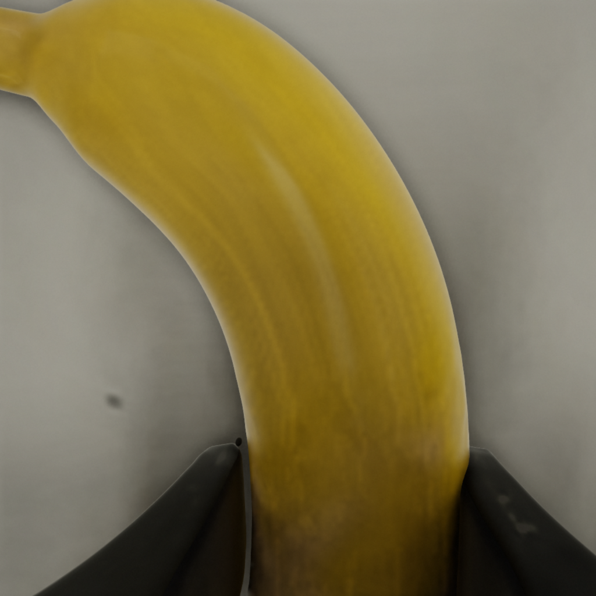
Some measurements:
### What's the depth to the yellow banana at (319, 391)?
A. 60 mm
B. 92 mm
B

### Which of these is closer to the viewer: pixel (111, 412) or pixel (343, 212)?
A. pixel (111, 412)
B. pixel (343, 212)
B

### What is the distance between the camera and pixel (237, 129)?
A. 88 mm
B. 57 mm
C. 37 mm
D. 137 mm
A

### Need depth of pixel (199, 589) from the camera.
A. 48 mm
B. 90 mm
B

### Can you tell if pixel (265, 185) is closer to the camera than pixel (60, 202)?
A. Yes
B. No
A

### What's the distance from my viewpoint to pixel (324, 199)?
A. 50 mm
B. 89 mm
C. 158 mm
B

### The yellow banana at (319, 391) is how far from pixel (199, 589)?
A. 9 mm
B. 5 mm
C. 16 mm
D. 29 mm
D

